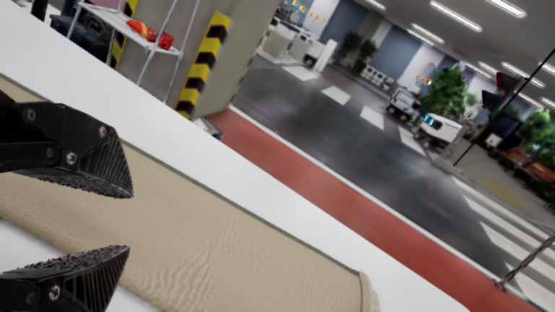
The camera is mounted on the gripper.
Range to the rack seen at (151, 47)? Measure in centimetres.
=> 193.6
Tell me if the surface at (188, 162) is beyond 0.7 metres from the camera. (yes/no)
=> no
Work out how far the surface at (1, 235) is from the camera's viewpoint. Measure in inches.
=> 9.3
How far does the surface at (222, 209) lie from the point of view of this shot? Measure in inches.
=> 15.0
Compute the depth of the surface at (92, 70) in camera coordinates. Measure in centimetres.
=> 51.8
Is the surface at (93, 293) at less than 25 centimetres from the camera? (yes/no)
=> yes
